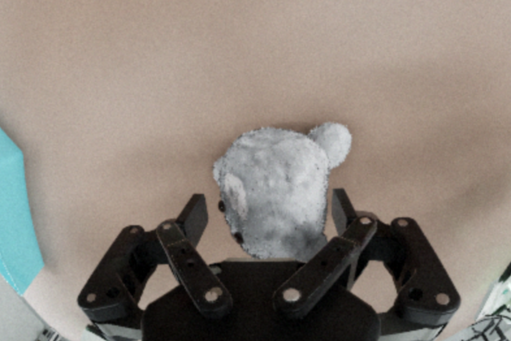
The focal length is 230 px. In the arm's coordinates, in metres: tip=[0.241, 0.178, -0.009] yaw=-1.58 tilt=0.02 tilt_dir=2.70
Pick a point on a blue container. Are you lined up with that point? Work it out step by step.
Blue container: pixel (18, 189)
Going straight down, the gripper lands at: (272, 175)
Gap right in the image ≈ -0.412 m
Gap up in the image ≈ -0.019 m
Image right, in the arm's axes = (cos(yaw), sin(yaw)) = (cos(-1.58), sin(-1.58)) = (-0.009, -1.000)
Image up, in the arm's axes = (-sin(yaw), cos(yaw)) = (1.000, -0.009)
Move = gap right × image right + gap up × image up = -0.412 × (-0.009, -1.000) + (-0.019) × (1.000, -0.009) = (-0.015, 0.412) m
Target = tip + move = (0.241, 0.178) + (-0.015, 0.412) = (0.226, 0.590) m
Length of the move = √((-0.015)² + 0.412²) = 0.412 m
Lined up (within 0.02 m)? 0.412 ≥ 0.02, so no
